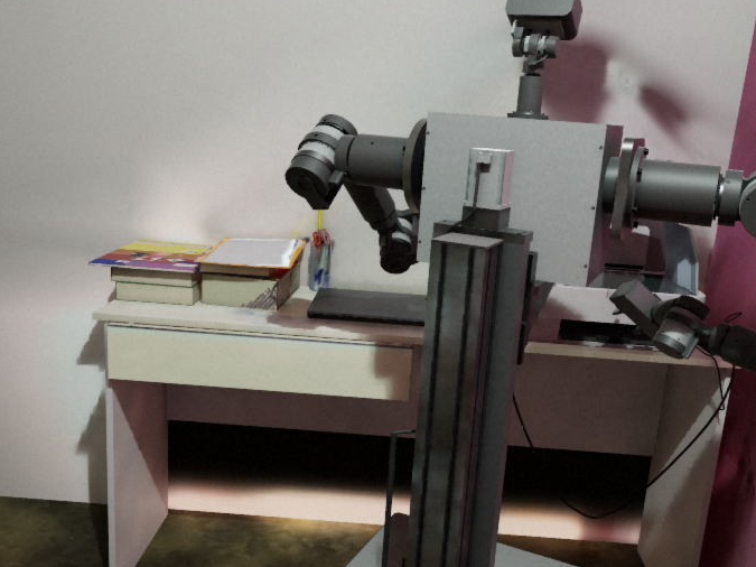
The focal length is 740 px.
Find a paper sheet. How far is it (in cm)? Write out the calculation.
Location: (246, 248)
Endpoints: (211, 252), (293, 252)
Size in pixels = 293 - 211 = 82 px
Physical size ≈ 20.1 cm
Depth = focal length * physical size / size in pixels = 740 * 20.1 / 82 = 181.4 cm
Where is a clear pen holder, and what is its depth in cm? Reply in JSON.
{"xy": [322, 272], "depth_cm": 200.0}
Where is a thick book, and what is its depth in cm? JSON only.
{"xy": [192, 294], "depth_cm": 178.7}
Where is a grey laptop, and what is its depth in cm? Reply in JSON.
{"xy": [406, 306], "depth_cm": 185.1}
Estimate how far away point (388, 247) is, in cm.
154.3
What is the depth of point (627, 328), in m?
1.823
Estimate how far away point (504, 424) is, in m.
1.111
